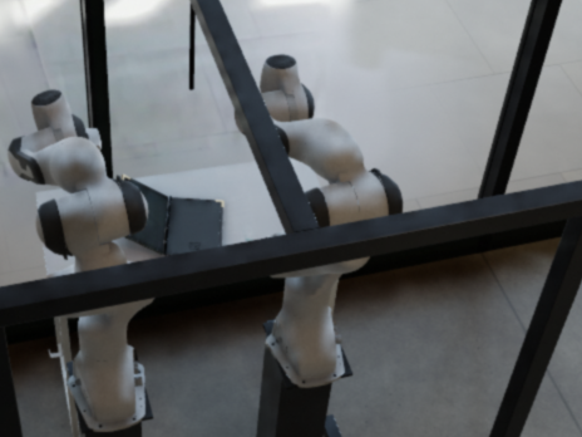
I'm trying to tell which is farther from the camera, the spot at pixel (496, 318) or the spot at pixel (260, 256). Reply in plain English.
Between the spot at pixel (496, 318) and the spot at pixel (260, 256), the greater distance from the camera belongs to the spot at pixel (496, 318).
Depth-wise, which is further back, the spot at pixel (491, 320) or the spot at pixel (167, 274)? Reply in plain English.
Seen from the camera, of the spot at pixel (491, 320) and the spot at pixel (167, 274) the further one is the spot at pixel (491, 320).
Camera distance of the spot at pixel (181, 296)? Reply in plain English.
The camera is separated from the spot at pixel (181, 296) by 13 ft.
